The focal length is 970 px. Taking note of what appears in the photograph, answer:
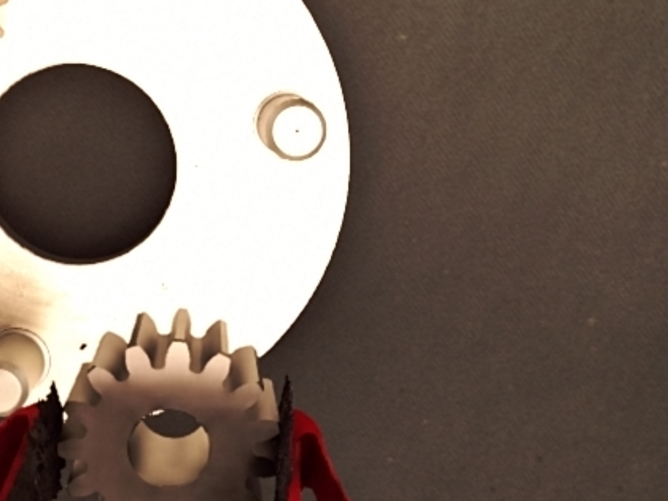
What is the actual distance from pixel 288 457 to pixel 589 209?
0.135m

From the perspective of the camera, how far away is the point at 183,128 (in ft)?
0.789

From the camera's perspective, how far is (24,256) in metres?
0.241

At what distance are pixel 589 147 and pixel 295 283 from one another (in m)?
0.084

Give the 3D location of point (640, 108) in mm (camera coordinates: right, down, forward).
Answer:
(78, -36, 264)

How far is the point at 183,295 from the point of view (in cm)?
24.8

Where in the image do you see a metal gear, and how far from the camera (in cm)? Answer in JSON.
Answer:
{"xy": [225, 407], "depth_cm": 17.6}

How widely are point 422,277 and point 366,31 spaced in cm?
6.6

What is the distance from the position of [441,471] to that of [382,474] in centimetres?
1.7

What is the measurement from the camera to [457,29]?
0.833ft

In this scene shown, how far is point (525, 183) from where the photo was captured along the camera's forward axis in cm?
26.3

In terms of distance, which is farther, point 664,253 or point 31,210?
point 664,253

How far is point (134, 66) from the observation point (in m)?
0.236

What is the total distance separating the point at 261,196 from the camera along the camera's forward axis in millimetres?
246

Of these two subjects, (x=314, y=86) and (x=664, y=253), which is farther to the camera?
(x=664, y=253)

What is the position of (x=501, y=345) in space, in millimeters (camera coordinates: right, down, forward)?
(45, 26, 271)

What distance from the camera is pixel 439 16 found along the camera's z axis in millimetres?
253
